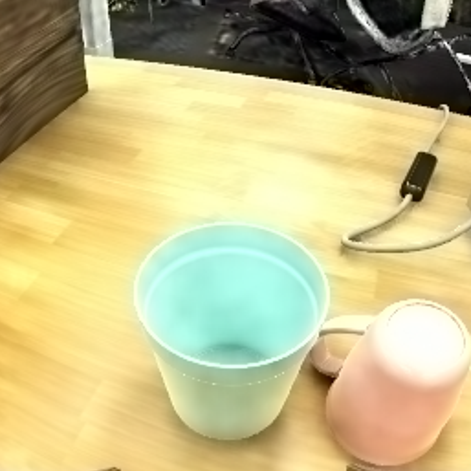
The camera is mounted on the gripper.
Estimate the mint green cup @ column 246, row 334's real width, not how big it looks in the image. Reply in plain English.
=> Measured across, the mint green cup @ column 246, row 334 comes to 7.1cm.
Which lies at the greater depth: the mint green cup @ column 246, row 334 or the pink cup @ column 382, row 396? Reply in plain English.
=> Of the mint green cup @ column 246, row 334 and the pink cup @ column 382, row 396, the one sitting further away is the mint green cup.
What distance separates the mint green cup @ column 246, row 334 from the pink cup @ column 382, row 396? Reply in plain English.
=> The distance separating the mint green cup @ column 246, row 334 and the pink cup @ column 382, row 396 is roughly 8.5cm.
